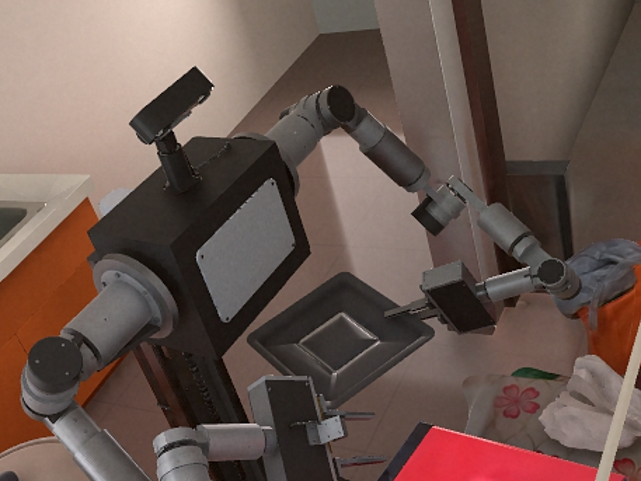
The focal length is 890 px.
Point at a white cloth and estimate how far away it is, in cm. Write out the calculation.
Pixel: (592, 427)
Opposite edges: (563, 445), (612, 369)
Span in the image = sqrt((612 - 563)**2 + (445 - 369)**2) = 90 px
Actual span ~ 16.9 cm
Depth = focal length * actual span / span in the image = 890 * 16.9 / 90 = 167.1 cm
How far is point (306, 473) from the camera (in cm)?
110.7
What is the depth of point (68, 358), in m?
1.217
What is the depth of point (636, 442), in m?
1.567
